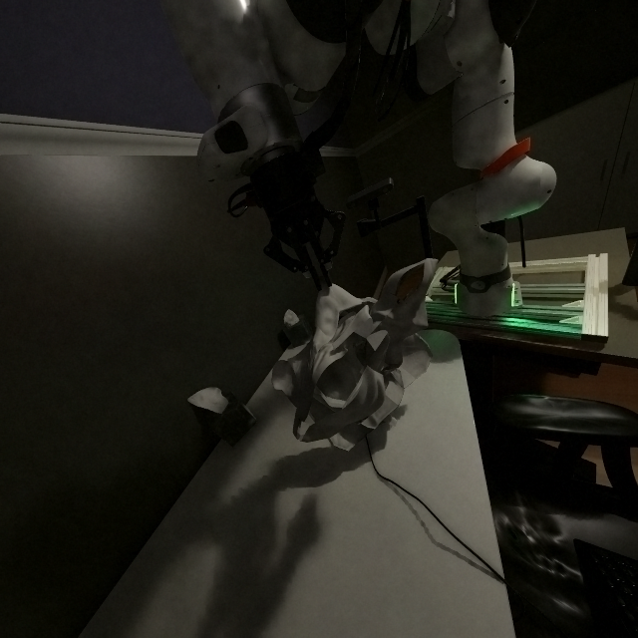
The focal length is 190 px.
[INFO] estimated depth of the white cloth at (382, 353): 20.4 cm.
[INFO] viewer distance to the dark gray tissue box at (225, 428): 65.4 cm.
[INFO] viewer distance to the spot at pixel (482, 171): 45.4 cm.
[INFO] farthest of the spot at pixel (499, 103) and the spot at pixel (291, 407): The spot at pixel (291, 407).
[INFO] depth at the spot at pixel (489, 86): 39.1 cm.
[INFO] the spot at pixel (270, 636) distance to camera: 32.5 cm.
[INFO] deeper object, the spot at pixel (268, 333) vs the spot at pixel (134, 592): The spot at pixel (268, 333).
